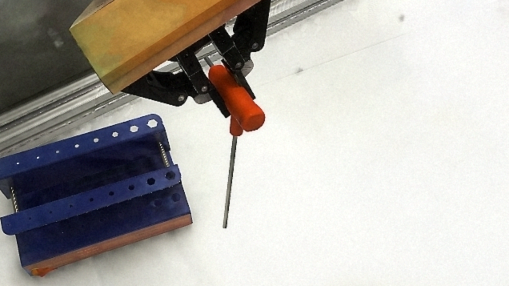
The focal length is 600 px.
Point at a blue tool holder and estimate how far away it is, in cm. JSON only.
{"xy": [110, 177], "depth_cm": 73.2}
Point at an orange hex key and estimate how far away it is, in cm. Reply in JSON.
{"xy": [250, 120], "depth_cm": 45.3}
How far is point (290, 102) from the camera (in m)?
0.785
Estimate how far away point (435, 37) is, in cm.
83.5
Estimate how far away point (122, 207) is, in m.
0.679
